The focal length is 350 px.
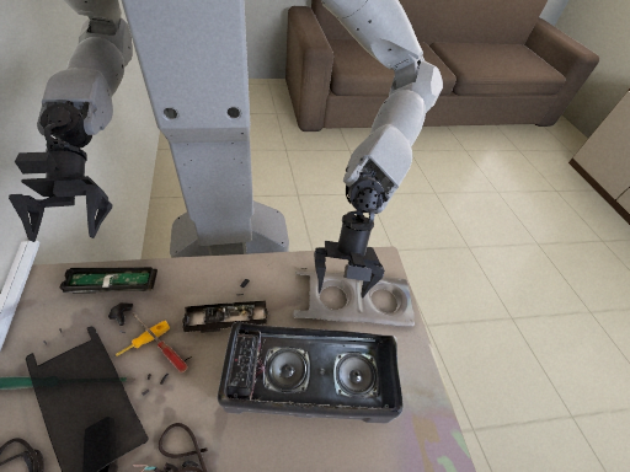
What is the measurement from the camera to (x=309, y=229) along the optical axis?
6.579ft

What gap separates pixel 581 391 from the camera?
1.56 metres

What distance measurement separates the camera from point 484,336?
1682 mm

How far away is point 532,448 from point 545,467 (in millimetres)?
71

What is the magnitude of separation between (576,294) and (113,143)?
2.45m

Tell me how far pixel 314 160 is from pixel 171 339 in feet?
6.10

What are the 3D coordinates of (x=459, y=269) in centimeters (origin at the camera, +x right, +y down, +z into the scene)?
(80.0, 18.7, 192.7)

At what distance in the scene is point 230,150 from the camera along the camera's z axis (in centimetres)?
83.7

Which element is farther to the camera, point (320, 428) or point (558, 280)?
point (558, 280)

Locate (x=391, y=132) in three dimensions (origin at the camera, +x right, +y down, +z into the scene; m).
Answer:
(0.150, -0.203, 0.680)

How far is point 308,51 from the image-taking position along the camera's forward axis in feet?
7.08

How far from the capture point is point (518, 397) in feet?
4.96

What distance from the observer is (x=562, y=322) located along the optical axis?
177.6cm

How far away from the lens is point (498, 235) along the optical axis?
2127mm

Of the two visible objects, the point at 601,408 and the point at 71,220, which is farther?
the point at 601,408

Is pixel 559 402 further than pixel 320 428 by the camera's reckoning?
Yes

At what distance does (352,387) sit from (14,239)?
835 mm
